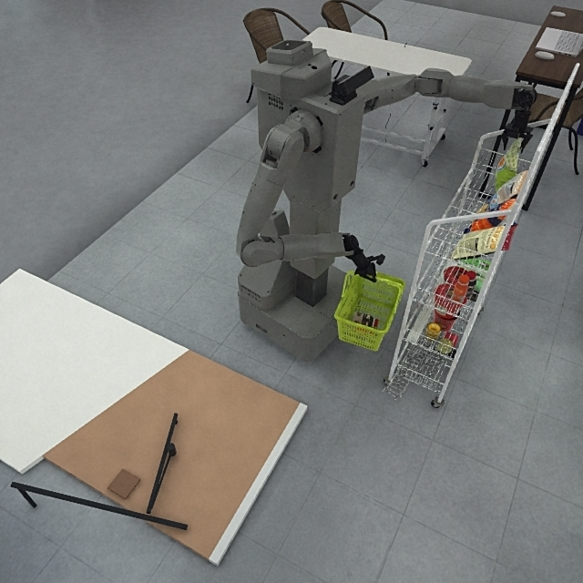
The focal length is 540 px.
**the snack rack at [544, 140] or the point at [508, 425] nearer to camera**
The snack rack at [544, 140]

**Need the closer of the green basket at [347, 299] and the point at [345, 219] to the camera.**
The green basket at [347, 299]

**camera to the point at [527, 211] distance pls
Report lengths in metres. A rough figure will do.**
3.7 m

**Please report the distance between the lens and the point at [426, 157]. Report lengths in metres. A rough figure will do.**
4.0 m

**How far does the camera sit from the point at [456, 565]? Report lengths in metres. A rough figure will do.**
2.2 m

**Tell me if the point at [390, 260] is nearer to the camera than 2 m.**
No

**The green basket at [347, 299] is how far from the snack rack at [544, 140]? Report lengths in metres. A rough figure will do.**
1.1 m

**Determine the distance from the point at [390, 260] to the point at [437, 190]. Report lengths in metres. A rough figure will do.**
0.8 m

